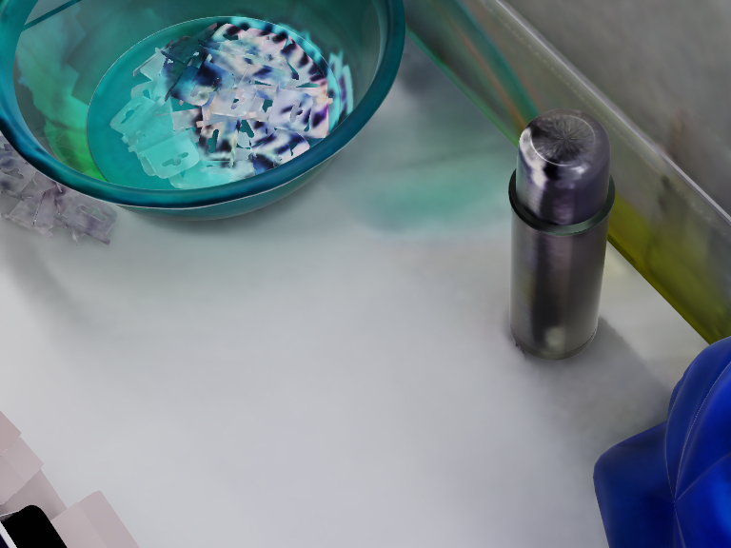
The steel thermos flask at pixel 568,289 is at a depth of 106.7 cm.
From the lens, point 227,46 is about 133.8 cm away.
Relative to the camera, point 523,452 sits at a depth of 111.5 cm.
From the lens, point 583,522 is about 108.2 cm away.
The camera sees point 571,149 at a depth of 97.0 cm.
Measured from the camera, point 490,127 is 128.2 cm away.
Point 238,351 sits 118.0 cm from the camera.
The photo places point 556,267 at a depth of 104.2 cm.
